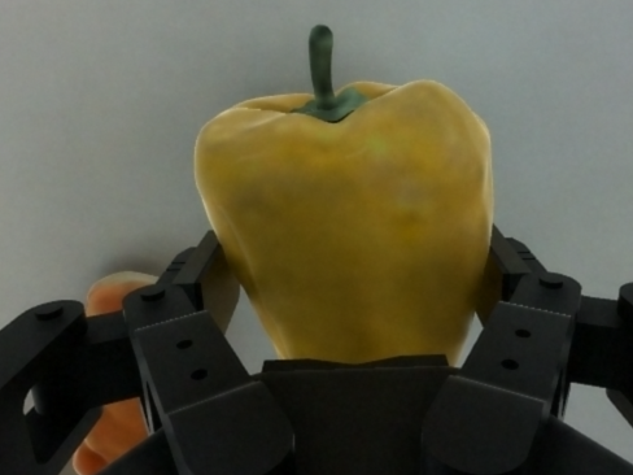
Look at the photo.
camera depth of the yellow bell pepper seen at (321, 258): 11.8 centimeters.
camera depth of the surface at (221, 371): 7.8 centimeters.
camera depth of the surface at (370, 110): 10.9 centimeters.
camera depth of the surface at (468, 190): 10.8 centimeters.
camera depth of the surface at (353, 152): 10.7 centimeters.
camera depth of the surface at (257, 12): 20.4 centimeters.
